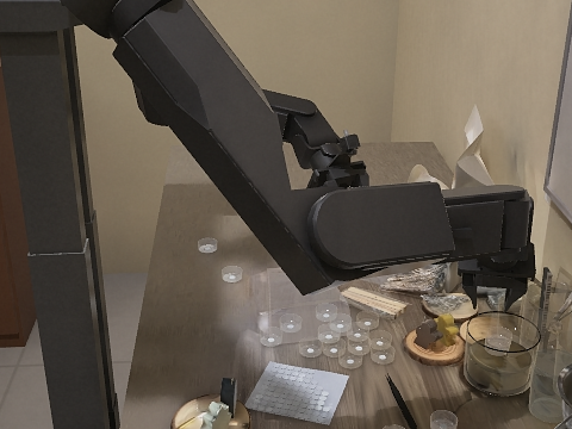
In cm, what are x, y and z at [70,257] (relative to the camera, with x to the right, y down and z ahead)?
(-29.4, 5.9, 113.1)

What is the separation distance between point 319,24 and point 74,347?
1713 millimetres

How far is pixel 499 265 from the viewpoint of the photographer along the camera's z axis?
1.068m

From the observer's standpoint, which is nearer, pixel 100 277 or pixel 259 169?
pixel 259 169

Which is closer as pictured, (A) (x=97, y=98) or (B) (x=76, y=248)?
(B) (x=76, y=248)

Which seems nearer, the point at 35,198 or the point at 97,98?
the point at 35,198

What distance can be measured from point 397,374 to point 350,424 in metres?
0.137

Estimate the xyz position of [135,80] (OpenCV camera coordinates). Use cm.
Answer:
(-15.5, -13.8, 84.8)

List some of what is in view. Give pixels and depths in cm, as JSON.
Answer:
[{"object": "brown candle", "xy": [426, 329], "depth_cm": 125.0}, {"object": "wooden coaster", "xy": [418, 355], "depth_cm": 125.2}, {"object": "black tweezers", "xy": [405, 409], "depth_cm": 114.2}]

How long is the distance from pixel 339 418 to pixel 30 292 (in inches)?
69.49

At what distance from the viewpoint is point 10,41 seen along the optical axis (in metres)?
1.002

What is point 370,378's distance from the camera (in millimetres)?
1216

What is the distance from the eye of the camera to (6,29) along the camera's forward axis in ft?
3.231

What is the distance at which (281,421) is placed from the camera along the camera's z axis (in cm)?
112.9

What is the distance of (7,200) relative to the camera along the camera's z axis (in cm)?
242.6

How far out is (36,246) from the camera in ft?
3.678

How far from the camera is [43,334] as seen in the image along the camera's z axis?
1.178m

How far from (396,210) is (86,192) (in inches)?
21.00
